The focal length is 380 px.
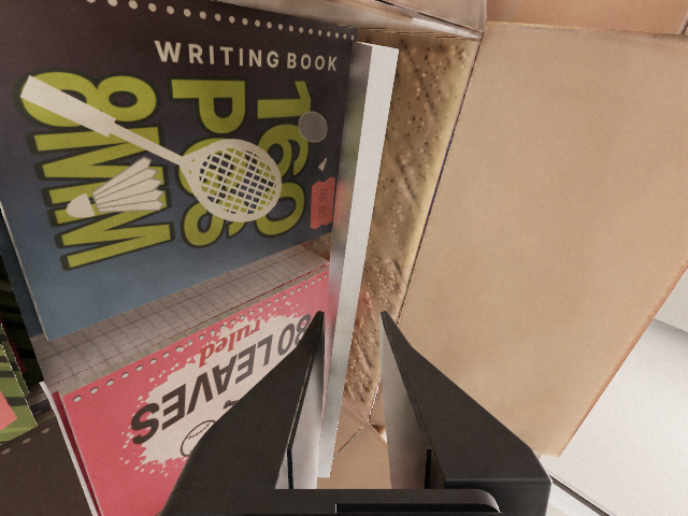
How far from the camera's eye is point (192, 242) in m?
0.215

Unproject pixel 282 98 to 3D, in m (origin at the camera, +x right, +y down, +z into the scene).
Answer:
(-0.036, -0.093, 0.222)

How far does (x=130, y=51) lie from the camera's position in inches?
6.12

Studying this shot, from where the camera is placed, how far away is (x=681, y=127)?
209 mm

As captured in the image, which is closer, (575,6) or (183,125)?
(183,125)

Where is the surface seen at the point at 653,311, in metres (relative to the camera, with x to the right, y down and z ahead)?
(0.216, 0.037, 0.267)

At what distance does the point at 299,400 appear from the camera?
3.67 inches

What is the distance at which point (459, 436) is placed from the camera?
81 mm

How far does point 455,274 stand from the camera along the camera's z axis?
0.274 metres

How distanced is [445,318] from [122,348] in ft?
0.715

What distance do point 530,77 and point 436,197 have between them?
0.082 metres

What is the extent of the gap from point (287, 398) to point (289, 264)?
0.727 ft

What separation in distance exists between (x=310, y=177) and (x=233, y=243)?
2.81 inches

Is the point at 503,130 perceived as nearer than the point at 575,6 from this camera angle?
Yes

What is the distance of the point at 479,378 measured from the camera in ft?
1.049

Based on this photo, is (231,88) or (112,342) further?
(112,342)

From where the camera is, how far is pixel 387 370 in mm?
125
